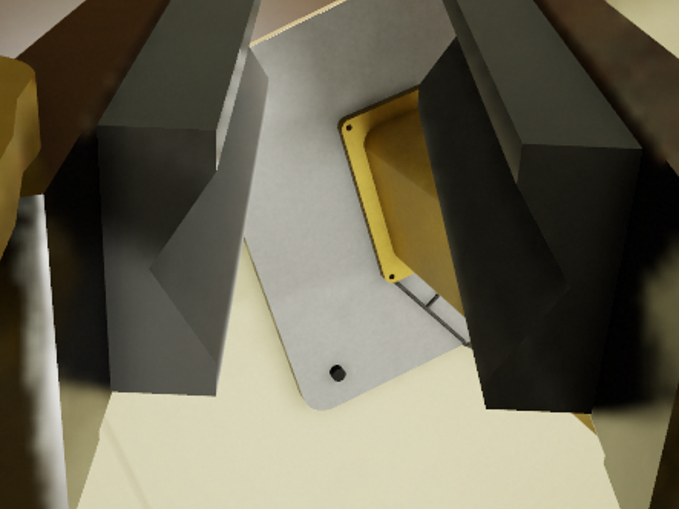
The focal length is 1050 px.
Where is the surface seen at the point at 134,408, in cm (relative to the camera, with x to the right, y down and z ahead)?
(-21.6, 16.2, 109.7)

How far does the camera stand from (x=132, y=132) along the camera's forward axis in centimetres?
6.5

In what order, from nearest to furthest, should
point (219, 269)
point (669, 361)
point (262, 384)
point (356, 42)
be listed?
1. point (669, 361)
2. point (219, 269)
3. point (356, 42)
4. point (262, 384)

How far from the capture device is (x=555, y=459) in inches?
53.95

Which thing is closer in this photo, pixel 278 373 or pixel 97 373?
pixel 97 373

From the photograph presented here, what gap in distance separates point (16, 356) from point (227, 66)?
0.030 metres

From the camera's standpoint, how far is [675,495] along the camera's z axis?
0.200 feet

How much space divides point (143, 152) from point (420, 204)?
90.1cm

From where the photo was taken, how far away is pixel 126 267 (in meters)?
0.070

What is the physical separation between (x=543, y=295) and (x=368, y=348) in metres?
1.095

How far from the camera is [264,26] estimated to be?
0.209 meters

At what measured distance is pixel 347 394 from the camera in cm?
117.6

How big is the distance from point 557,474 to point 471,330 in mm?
1358

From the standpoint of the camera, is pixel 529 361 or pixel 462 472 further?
pixel 462 472

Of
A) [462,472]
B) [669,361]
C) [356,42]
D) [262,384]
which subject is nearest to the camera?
[669,361]

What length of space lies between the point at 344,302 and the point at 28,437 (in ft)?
3.509

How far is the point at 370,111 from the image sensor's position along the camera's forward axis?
103.7 centimetres

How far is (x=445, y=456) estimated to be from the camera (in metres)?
1.294

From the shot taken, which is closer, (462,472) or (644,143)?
(644,143)

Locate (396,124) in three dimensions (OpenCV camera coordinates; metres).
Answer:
(0.055, -0.127, 1.033)

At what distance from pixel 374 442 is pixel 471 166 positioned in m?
1.165

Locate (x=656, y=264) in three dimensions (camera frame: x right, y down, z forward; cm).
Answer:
(1.9, 0.1, 6.3)

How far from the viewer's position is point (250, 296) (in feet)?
3.608
